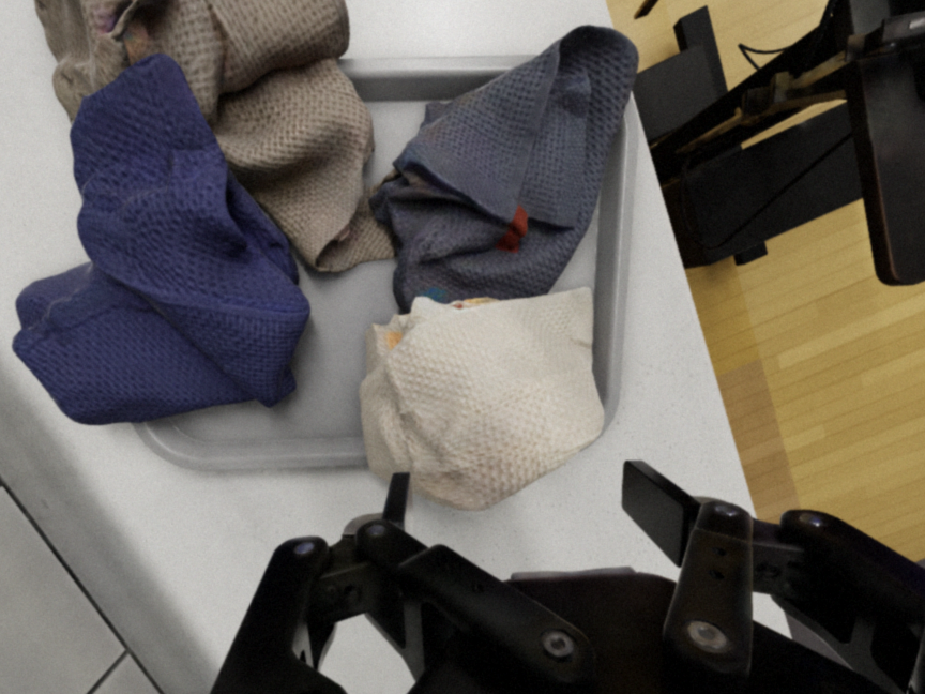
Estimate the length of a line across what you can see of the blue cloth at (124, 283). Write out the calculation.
Physical span: about 19.8 cm
Opposite edges: (14, 352), (255, 202)
Apparent span = sqrt((255 - 14)^2 + (352 - 202)^2) = 284 px
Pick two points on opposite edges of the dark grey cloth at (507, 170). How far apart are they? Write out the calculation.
Physical span: about 14.1 cm
Opposite edges: (423, 120), (590, 220)
Apparent span = sqrt((590 - 423)^2 + (220 - 120)^2) = 195 px
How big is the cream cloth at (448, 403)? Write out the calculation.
Physical span: about 17.4 cm
Opposite edges: (360, 409), (598, 395)
Apparent span = sqrt((598 - 360)^2 + (409 - 395)^2) = 238 px
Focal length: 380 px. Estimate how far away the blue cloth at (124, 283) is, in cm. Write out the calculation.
Depth = focal length * physical span / apparent span = 380 * 19.8 / 284 = 26.5 cm
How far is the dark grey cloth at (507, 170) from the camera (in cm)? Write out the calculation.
Depth = focal length * physical span / apparent span = 380 * 14.1 / 195 = 27.5 cm
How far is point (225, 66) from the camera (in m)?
0.229
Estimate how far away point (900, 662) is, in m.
0.082
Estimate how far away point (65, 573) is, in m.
0.361
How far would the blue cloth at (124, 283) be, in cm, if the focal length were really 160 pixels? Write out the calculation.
Depth = focal length * physical span / apparent span = 160 * 19.8 / 284 = 11.2 cm
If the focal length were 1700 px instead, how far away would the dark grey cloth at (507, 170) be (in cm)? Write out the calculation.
Depth = focal length * physical span / apparent span = 1700 * 14.1 / 195 = 122.9 cm
